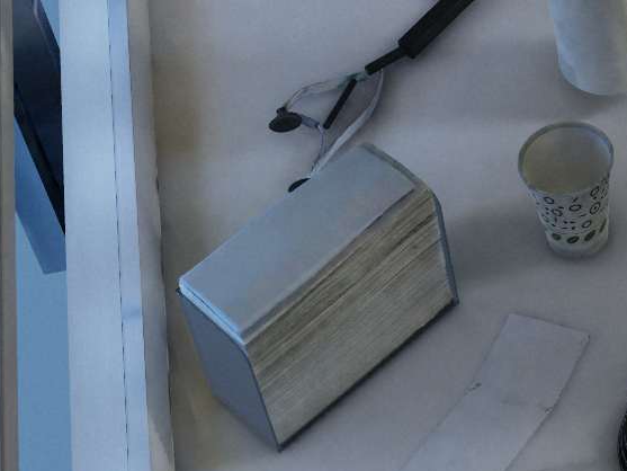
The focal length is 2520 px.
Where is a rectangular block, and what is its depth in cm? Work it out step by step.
Pixel: (252, 255)
Opposite edges: (209, 306), (388, 164)
Size in pixels = √((388 − 209)² + (306 − 164)²) = 228 px
Actual size ≈ 20.9 cm
Depth = focal length × actual size / size in pixels = 2520 × 20.9 / 228 = 231.0 cm
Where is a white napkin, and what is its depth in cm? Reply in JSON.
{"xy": [481, 459], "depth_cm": 227.1}
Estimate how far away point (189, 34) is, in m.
2.64
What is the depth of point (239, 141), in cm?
254.5
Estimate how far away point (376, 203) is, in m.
2.22
